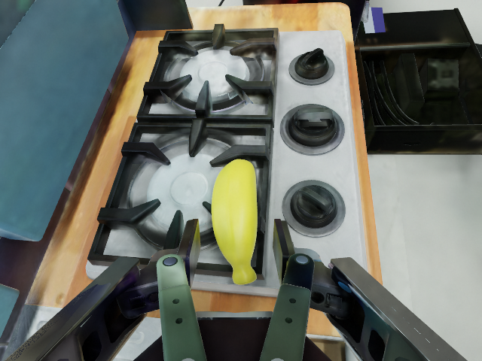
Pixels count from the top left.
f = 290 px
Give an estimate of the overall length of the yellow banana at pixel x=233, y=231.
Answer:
About 86 mm, I think.
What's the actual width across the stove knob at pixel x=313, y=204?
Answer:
I'd put it at 37 mm.
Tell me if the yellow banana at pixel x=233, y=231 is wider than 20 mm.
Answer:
yes
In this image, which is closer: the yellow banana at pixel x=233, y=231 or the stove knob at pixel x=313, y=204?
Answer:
The yellow banana is in front.
